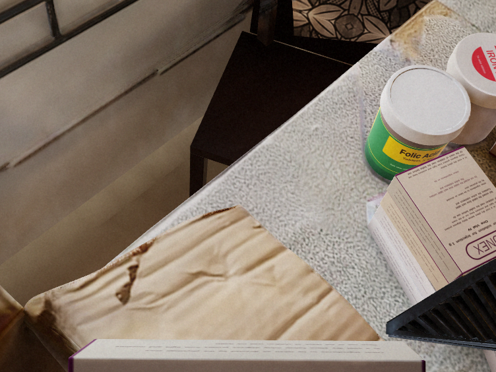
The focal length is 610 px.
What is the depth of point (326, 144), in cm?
64.5
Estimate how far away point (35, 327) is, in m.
0.298
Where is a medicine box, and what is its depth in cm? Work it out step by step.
Location: (442, 219)
Opposite edges: (418, 238), (494, 187)
Size in the image = sqrt((494 - 418)^2 + (238 - 187)^2) = 92 px
Actual size: about 7.9 cm
Distance from the camera = focal length * actual size / size in the image = 610 * 7.9 / 92 = 52.4 cm
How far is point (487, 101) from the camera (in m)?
0.586
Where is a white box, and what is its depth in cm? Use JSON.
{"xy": [408, 260], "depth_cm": 54.7}
